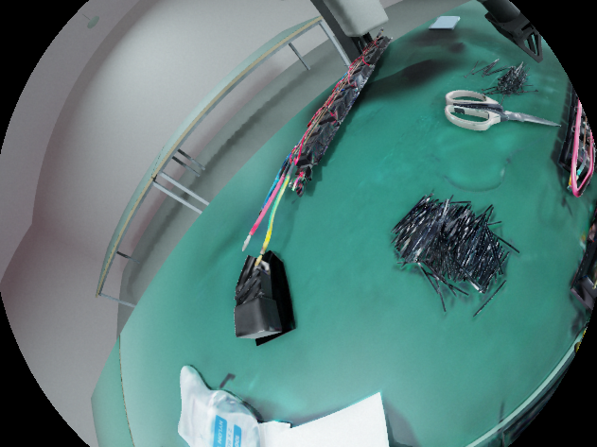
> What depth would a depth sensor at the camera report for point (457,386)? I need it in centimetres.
About 10.2 centimeters.
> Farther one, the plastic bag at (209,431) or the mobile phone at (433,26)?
The mobile phone.
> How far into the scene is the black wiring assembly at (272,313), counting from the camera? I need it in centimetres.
About 22.3 centimeters.
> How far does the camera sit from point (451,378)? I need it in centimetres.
About 10.9 centimeters.
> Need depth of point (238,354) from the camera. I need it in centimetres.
About 24.3 centimeters.
